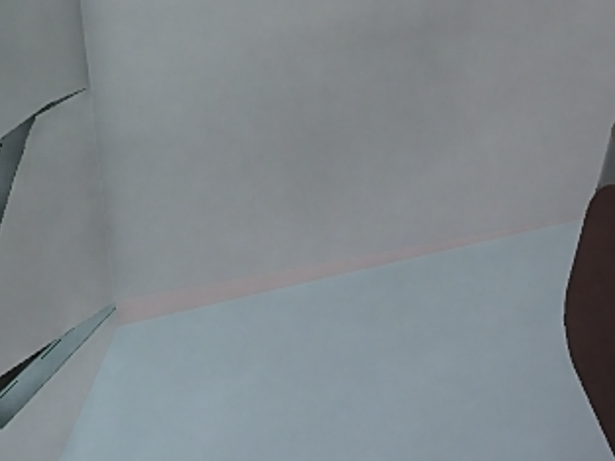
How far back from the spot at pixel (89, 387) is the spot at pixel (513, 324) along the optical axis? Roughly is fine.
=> 4cm
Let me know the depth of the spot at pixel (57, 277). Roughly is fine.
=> 17cm
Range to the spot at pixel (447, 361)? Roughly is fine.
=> 23cm
